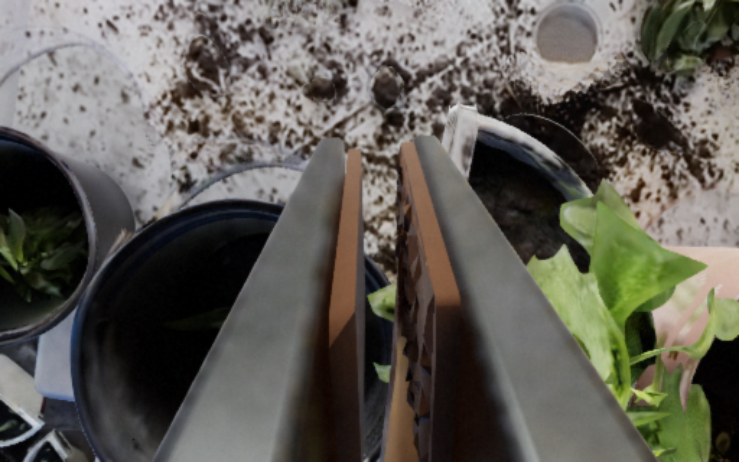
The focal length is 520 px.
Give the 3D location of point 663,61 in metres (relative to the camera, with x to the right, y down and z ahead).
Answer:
(0.187, -0.108, 0.333)

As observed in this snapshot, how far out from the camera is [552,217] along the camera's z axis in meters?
0.249

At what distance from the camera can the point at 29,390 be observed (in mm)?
961

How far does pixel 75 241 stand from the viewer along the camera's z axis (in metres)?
0.300

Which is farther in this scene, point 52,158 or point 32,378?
point 32,378

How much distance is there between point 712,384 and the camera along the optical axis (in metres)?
0.269

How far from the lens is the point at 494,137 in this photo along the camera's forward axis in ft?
0.765

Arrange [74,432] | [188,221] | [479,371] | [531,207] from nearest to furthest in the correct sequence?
[479,371] < [188,221] < [531,207] < [74,432]

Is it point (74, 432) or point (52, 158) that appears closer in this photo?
point (52, 158)

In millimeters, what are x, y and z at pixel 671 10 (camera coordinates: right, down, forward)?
(184, -134, 319)

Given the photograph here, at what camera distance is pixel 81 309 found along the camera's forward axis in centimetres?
21.3

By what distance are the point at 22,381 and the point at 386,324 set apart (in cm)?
100.1

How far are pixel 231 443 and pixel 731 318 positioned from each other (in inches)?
8.29

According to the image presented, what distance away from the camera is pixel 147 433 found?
243 mm

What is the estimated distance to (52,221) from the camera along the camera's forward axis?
296mm

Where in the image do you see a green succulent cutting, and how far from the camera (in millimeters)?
(46, 234), 296 millimeters

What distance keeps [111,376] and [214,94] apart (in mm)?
168

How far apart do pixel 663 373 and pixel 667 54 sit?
222mm
